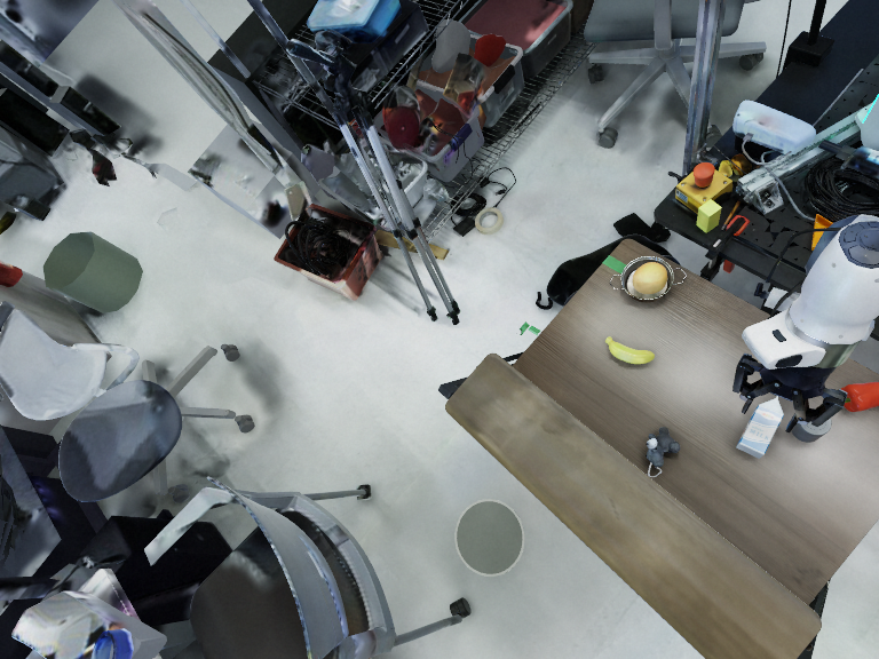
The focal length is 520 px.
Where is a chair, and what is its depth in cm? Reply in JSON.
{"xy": [123, 445], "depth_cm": 170.6}
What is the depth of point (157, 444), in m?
1.66
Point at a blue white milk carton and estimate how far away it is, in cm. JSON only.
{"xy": [761, 425], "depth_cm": 88.4}
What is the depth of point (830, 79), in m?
1.10
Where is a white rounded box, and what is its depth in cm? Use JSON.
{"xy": [782, 133], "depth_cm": 98.3}
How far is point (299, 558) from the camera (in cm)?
112.6
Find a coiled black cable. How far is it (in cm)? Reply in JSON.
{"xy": [837, 211], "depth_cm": 95.3}
